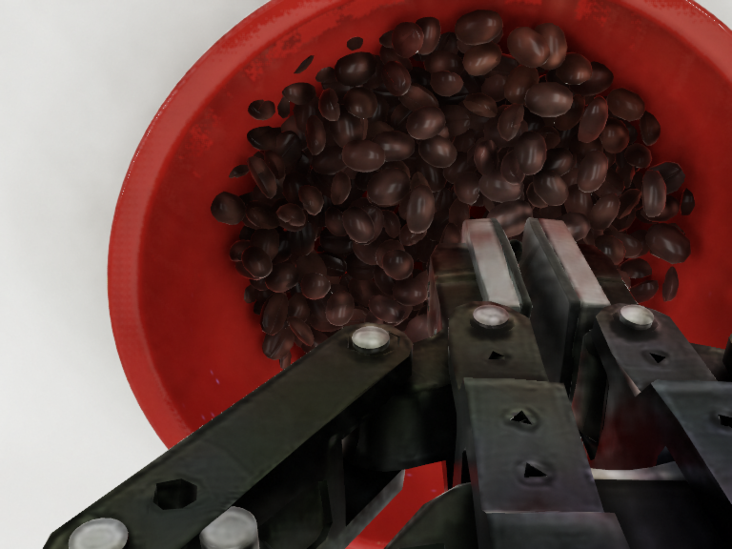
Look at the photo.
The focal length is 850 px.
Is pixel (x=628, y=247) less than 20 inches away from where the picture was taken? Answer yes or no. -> Yes.
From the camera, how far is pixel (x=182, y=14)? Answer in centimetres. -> Roughly 21.8 centimetres from the viewpoint.
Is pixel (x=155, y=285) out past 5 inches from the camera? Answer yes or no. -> Yes.
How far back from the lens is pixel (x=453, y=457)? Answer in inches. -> Looks like 5.0 inches.
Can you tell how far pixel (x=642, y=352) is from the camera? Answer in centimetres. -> It's about 12.0 centimetres away.
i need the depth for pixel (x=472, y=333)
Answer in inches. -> Pixel (x=472, y=333) sits about 4.8 inches away.
